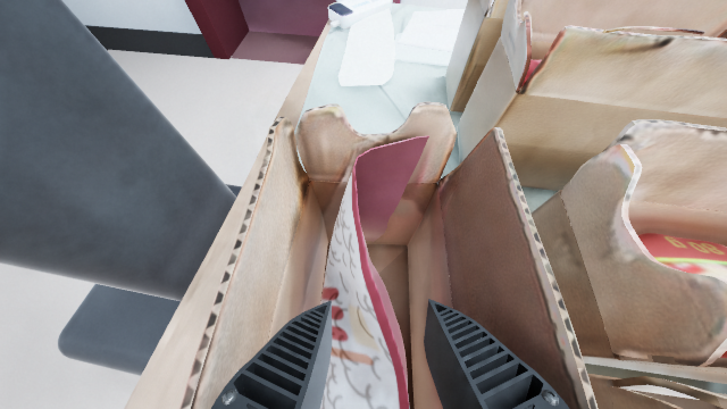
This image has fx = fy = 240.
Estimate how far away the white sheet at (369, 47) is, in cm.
49.5
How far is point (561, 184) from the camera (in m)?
0.32
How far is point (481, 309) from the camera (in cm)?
11.8
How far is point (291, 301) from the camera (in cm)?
16.2
